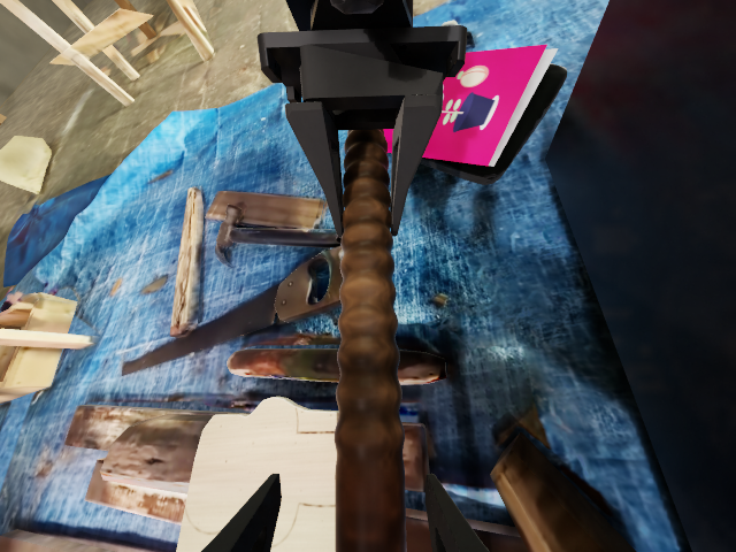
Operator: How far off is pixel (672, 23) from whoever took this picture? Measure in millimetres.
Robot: 153
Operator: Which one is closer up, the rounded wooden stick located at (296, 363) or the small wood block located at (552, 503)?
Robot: small wood block
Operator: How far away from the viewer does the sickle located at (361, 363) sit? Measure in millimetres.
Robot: 120
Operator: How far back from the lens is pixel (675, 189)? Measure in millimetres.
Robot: 164
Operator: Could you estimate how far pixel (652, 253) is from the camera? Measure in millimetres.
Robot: 188
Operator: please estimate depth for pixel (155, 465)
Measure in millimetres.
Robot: 329
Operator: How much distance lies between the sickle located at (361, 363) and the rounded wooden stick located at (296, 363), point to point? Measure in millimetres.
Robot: 242
